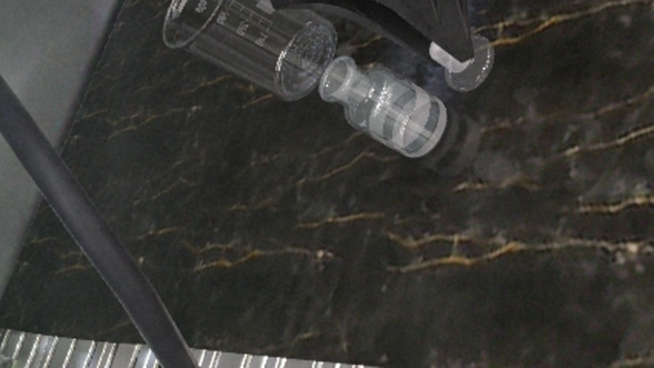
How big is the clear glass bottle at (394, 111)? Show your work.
Actual size: about 8.6 cm
Opposite edges: (324, 71), (439, 137)
Apparent size = sqrt((439 - 324)^2 + (137 - 71)^2) = 133 px
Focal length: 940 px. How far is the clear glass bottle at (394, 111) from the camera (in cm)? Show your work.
Distance = focal length * actual size / apparent size = 940 * 8.6 / 133 = 60.8 cm
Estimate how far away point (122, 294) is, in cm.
10.9
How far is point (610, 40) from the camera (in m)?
0.548
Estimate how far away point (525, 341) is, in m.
0.497
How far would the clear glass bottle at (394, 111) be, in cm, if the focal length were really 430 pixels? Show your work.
Distance = focal length * actual size / apparent size = 430 * 8.6 / 133 = 27.8 cm
